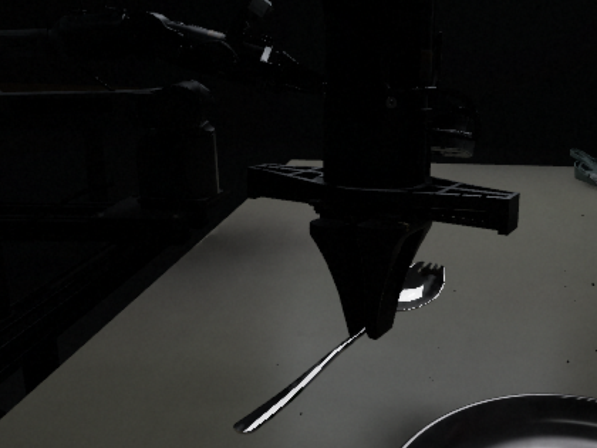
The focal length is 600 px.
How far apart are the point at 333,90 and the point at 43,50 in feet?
1.989

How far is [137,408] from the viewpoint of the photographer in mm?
420

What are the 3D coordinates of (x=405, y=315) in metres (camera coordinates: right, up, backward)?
(0.098, -0.080, -0.521)

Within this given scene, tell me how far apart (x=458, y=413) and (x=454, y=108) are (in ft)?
0.604

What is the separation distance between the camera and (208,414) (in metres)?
0.405

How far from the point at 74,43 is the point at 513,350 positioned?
63.1 centimetres

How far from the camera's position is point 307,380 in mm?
304

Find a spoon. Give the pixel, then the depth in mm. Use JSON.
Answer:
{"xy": [262, 411], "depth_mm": 283}

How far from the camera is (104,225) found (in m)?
0.841

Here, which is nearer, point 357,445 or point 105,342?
point 357,445

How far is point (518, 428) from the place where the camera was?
0.343 m

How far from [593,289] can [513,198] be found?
325mm

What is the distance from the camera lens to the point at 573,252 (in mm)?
650

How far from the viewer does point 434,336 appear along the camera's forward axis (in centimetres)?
47.8

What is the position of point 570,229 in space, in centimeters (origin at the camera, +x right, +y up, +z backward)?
(36.3, -1.0, -73.6)

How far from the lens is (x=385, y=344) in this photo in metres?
0.472
